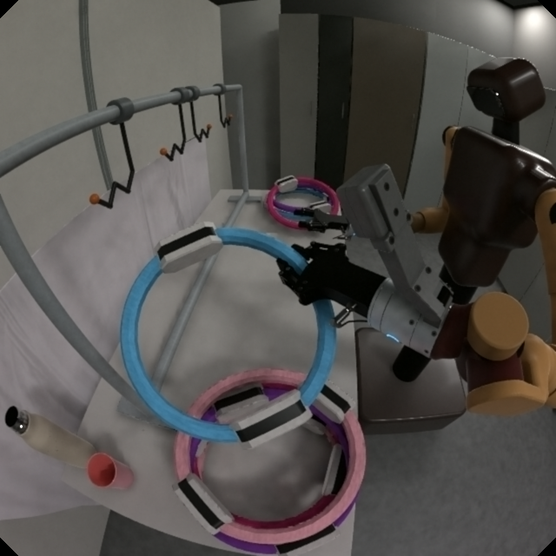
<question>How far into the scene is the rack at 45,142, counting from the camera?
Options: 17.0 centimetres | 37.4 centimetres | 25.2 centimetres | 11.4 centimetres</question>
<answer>17.0 centimetres</answer>
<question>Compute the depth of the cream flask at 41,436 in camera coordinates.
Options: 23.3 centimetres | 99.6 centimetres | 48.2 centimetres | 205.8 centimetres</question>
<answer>23.3 centimetres</answer>
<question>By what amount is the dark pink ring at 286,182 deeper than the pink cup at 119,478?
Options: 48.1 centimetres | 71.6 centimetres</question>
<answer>71.6 centimetres</answer>
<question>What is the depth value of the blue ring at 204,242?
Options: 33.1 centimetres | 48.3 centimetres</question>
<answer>33.1 centimetres</answer>
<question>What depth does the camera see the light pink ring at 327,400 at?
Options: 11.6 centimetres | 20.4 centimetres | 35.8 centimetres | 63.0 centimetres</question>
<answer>35.8 centimetres</answer>
